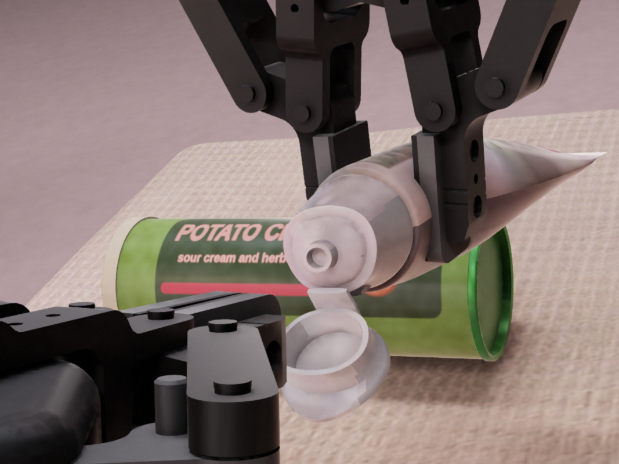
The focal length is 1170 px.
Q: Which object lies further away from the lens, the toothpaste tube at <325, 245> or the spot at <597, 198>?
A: spot at <597, 198>
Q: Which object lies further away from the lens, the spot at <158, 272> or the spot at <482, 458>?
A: spot at <158, 272>
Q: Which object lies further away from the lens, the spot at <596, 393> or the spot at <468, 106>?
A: spot at <596, 393>
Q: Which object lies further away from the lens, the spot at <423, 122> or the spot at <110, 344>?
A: spot at <423, 122>
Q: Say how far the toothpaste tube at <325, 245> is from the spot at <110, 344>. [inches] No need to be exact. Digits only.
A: 5
